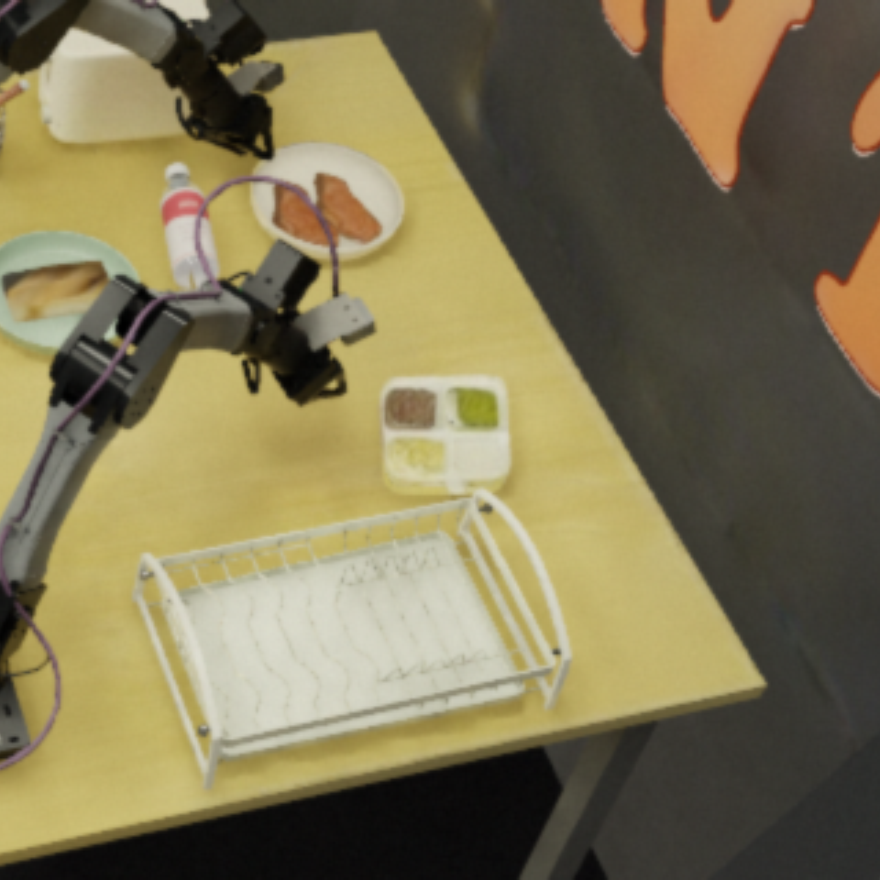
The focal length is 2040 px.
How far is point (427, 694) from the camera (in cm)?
215.9
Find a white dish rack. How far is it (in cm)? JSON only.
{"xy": [471, 507], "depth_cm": 234.5}
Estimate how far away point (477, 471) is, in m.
2.456
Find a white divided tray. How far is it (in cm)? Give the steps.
Location: (433, 413)
Opposite edges: (379, 437), (508, 433)
Size in pixels = sqrt((508 - 379)^2 + (437 - 433)^2) = 129 px
Real size ≈ 16.2 cm
Depth = focal length * real size / size in pixels = 2040 * 16.2 / 129 = 256.2 cm
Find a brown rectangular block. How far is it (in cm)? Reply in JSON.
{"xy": [53, 306], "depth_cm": 252.5}
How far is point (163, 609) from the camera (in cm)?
225.1
